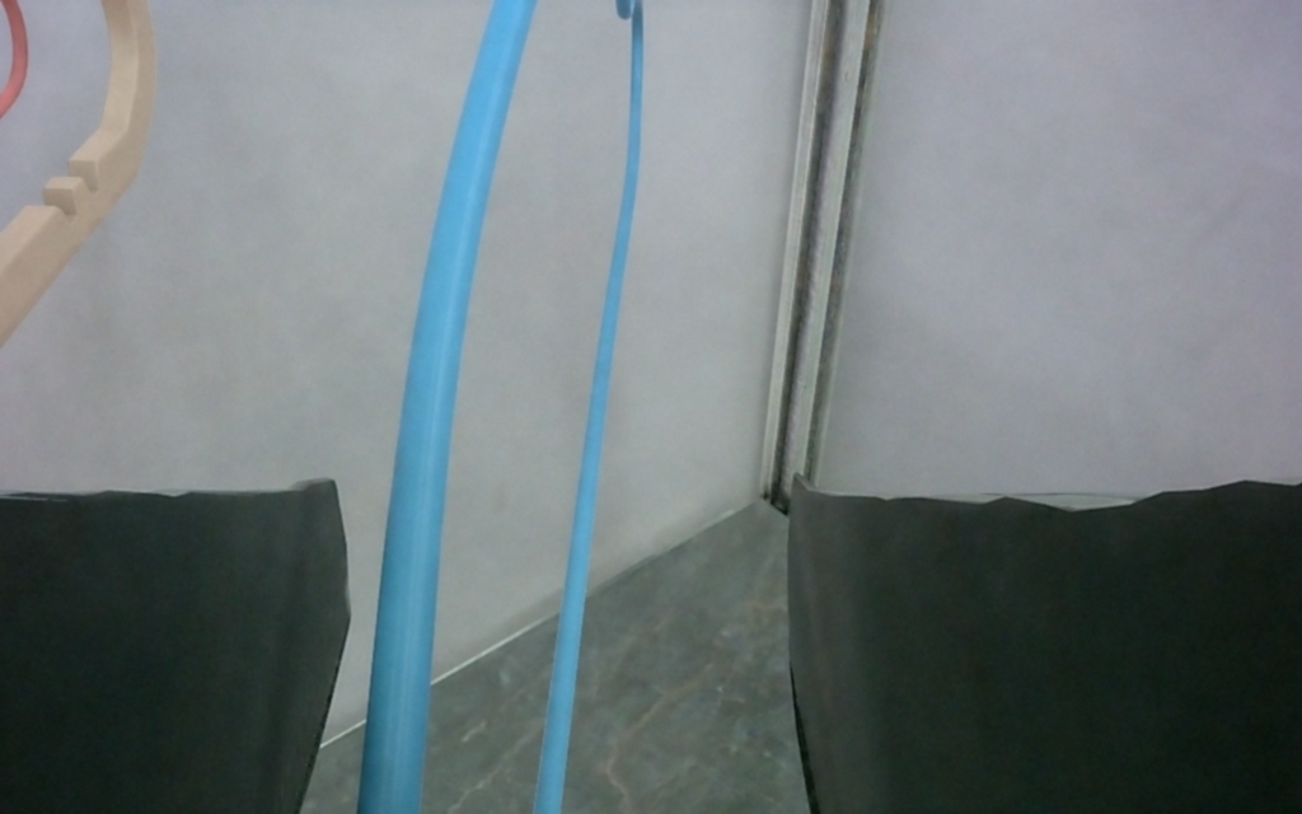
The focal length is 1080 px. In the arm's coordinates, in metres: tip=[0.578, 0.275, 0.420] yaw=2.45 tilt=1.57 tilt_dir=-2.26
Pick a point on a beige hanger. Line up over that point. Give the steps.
Beige hanger: pixel (75, 196)
Where the gripper would land: below the image
Offset right in the image ≈ -0.130 m
Offset up in the image ≈ 0.169 m
Image right, in the arm's axes = (cos(yaw), sin(yaw)) = (cos(2.45), sin(2.45)) = (-0.770, 0.638)
Image up, in the arm's axes = (-sin(yaw), cos(yaw)) = (-0.638, -0.770)
Move = offset right × image right + offset up × image up = -0.130 × (-0.770, 0.638) + 0.169 × (-0.638, -0.770) = (-0.008, -0.213) m
Target = tip + move = (0.578, 0.275) + (-0.008, -0.213) = (0.570, 0.062) m
Length of the move = √((-0.008)² + (-0.213)²) = 0.213 m
Already lined up (within 0.02 m)? 0.213 ≥ 0.02, so no
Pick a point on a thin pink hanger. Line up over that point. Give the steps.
Thin pink hanger: pixel (13, 84)
Where the gripper would land: below the image
Offset right in the image ≈ -0.164 m
Offset up in the image ≈ 0.215 m
Image right, in the arm's axes = (cos(yaw), sin(yaw)) = (cos(2.45), sin(2.45)) = (-0.770, 0.638)
Image up, in the arm's axes = (-sin(yaw), cos(yaw)) = (-0.638, -0.770)
Move = offset right × image right + offset up × image up = -0.164 × (-0.770, 0.638) + 0.215 × (-0.638, -0.770) = (-0.011, -0.270) m
Target = tip + move = (0.578, 0.275) + (-0.011, -0.270) = (0.567, 0.005) m
Length of the move = √((-0.011)² + (-0.270)²) = 0.270 m
Already lined up (within 0.02 m)? 0.270 ≥ 0.02, so no
